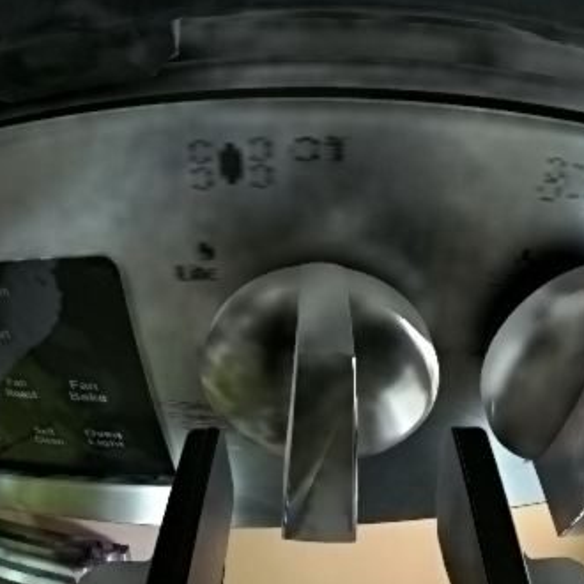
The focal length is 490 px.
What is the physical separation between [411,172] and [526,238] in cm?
3.0

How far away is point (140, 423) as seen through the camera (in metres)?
0.140

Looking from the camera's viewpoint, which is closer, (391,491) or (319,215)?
(319,215)

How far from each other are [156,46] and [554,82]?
0.093 meters

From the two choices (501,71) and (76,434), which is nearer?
(501,71)

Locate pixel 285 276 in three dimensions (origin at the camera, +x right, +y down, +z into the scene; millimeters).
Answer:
(-1, -3, 97)

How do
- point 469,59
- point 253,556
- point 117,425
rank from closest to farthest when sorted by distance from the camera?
point 469,59 → point 117,425 → point 253,556

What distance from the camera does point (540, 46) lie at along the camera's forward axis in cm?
10.7

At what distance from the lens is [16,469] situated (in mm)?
160

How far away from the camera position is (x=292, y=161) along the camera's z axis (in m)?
0.094

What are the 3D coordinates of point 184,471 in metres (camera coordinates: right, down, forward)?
(-0.017, 0.028, 0.074)

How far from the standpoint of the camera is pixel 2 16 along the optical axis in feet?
0.255

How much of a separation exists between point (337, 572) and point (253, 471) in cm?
125.9

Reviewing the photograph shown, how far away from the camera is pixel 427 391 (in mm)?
102

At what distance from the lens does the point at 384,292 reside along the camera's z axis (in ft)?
0.315

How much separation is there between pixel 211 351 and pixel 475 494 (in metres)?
0.060

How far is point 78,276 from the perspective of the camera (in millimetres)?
115
